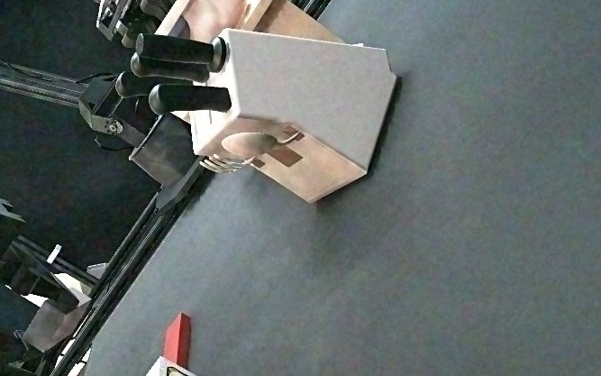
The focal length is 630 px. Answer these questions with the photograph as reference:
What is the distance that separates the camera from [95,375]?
2.604 feet

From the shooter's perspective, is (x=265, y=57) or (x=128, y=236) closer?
(x=265, y=57)

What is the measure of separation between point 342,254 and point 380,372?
109 mm

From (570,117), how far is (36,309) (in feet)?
5.631

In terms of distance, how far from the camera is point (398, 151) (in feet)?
1.378

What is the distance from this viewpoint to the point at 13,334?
488 mm

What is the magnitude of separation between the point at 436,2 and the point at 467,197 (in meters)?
0.242

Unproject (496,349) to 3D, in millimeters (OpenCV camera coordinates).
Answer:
(75, 62, 253)

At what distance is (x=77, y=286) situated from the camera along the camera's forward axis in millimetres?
1783

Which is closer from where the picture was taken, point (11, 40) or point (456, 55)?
point (456, 55)

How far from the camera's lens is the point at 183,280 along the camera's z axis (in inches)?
27.22

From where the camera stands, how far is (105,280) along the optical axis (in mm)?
1104

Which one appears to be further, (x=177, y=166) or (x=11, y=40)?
(x=11, y=40)

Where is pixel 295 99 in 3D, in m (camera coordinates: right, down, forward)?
(-0.004, -0.059, 0.417)

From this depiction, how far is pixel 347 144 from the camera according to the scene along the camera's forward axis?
16.84 inches

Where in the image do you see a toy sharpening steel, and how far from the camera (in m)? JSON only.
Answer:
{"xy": [195, 50], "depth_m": 0.393}

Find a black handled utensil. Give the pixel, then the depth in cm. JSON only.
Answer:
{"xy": [196, 97], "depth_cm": 37.6}

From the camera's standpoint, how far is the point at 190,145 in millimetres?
863

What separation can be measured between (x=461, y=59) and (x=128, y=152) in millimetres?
781
